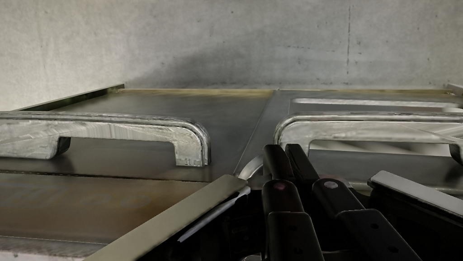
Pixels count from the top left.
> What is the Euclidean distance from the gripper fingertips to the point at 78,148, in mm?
230 mm
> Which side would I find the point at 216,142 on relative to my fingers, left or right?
Left
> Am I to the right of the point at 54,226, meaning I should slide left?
Yes
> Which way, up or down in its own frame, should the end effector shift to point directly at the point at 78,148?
Down
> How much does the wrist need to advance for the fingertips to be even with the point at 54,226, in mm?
10 mm
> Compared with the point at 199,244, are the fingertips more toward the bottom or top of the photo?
Top
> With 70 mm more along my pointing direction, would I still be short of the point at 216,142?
Yes
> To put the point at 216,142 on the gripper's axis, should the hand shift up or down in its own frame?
Down
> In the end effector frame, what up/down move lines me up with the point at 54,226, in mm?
39 mm down
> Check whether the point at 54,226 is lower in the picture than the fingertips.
Yes
